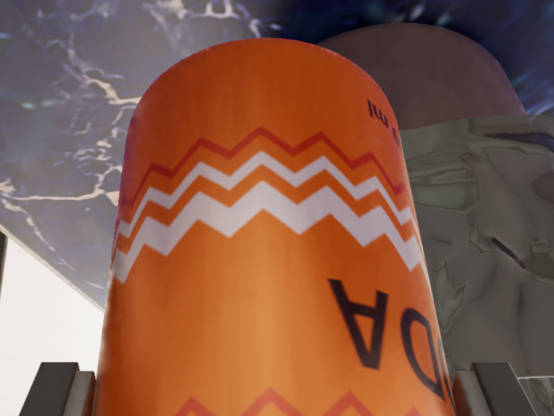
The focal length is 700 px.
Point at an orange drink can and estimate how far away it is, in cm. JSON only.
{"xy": [206, 399], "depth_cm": 9.9}
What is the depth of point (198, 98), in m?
0.138
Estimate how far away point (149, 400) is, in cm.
10.4
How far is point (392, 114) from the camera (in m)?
0.156
